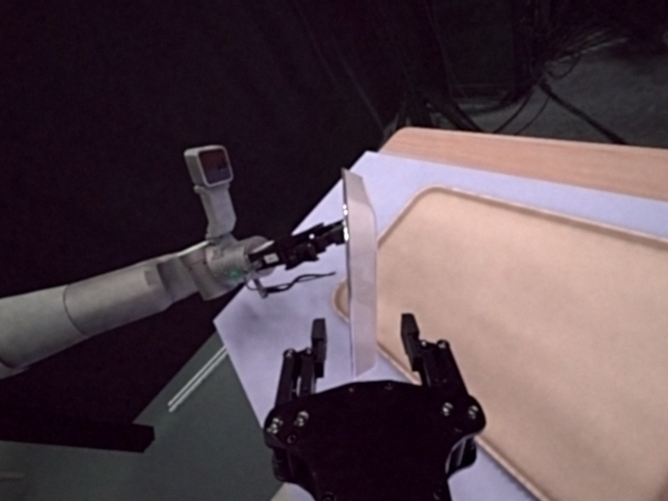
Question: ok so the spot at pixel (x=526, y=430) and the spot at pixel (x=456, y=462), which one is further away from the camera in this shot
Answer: The spot at pixel (x=526, y=430), I'd say.

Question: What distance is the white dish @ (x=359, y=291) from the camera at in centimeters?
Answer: That's 17.4 centimeters.

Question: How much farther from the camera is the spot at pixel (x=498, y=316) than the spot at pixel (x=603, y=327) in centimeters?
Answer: About 5.6 centimeters.

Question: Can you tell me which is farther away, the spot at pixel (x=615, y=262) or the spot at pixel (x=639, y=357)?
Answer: The spot at pixel (x=615, y=262), by depth.

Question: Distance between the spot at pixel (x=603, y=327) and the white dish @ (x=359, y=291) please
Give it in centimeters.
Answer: Around 25.0 centimeters, point to point.

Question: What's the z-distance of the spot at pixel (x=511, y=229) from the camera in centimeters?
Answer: The spot at pixel (x=511, y=229) sits about 35.0 centimeters away.

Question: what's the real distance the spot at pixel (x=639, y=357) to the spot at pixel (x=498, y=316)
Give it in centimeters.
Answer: The distance is about 11.3 centimeters.

